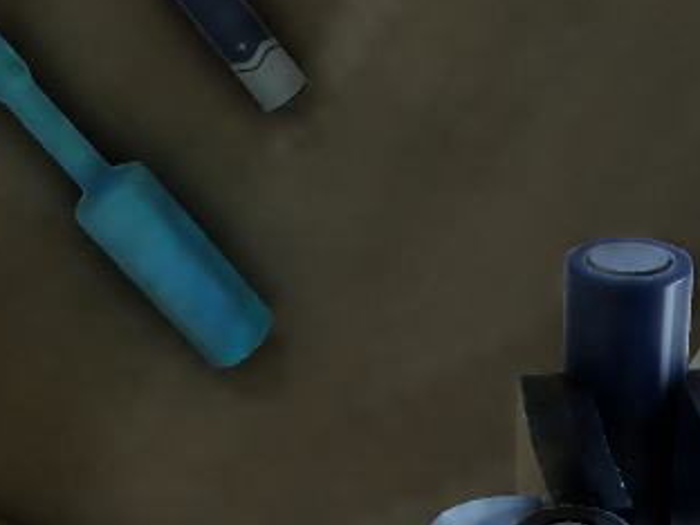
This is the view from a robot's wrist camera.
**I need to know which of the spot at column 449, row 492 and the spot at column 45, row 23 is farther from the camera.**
the spot at column 449, row 492

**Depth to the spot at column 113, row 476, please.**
about 43 cm

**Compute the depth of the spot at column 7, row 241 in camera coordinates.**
about 41 cm

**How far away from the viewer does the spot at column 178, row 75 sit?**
about 40 cm

